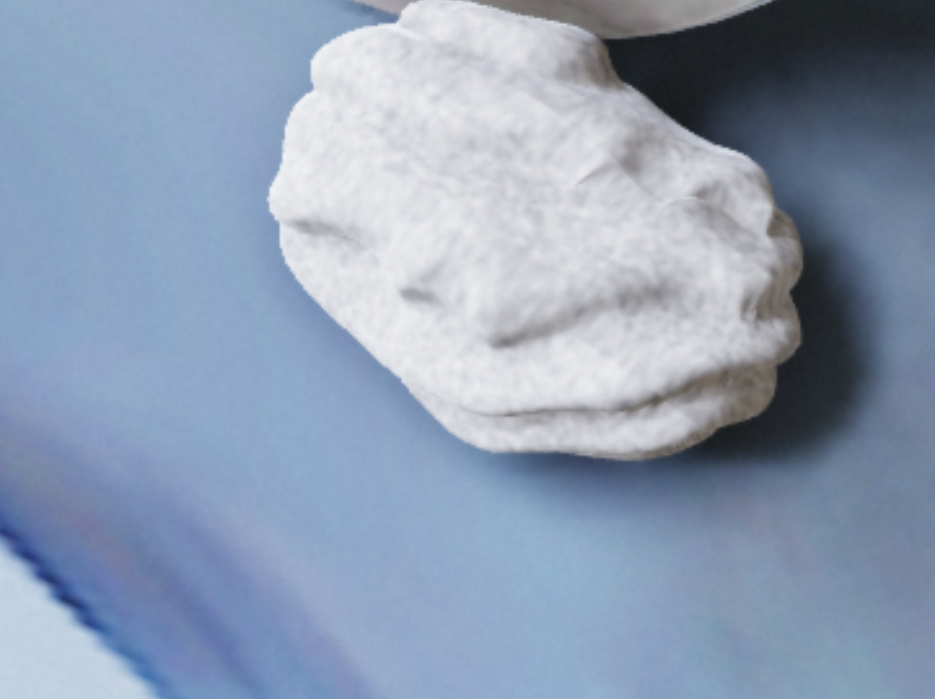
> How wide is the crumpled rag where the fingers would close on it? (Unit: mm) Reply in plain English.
It measures about 89mm.
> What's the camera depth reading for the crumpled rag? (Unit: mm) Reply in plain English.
409mm, roughly.
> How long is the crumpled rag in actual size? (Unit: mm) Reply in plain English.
Best guess, 133mm.
